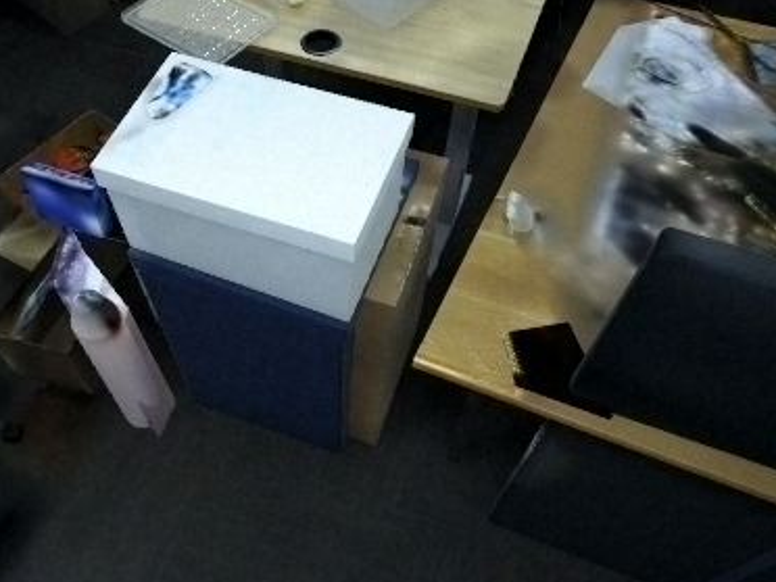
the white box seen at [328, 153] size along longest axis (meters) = 0.51
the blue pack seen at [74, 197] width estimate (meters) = 0.19
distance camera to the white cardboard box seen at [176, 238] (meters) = 1.39
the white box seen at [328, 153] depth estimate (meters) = 1.27
